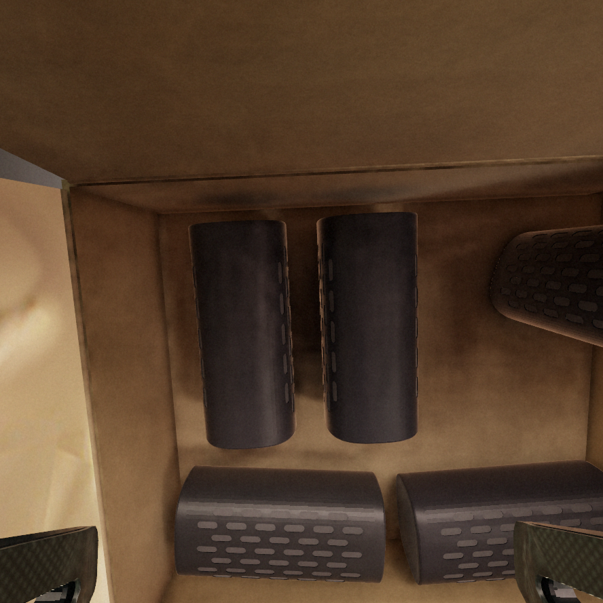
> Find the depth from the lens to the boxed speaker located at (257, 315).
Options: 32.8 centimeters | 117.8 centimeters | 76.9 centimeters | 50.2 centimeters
32.8 centimeters
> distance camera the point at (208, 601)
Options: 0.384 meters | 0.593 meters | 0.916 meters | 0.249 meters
0.384 meters
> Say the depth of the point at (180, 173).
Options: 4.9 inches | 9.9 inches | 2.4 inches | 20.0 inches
9.9 inches
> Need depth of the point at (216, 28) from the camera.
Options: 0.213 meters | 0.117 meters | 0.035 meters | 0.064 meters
0.117 meters
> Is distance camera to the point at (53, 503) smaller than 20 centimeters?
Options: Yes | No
No
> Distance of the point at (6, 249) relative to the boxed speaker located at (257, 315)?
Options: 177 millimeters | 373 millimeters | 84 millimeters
177 millimeters
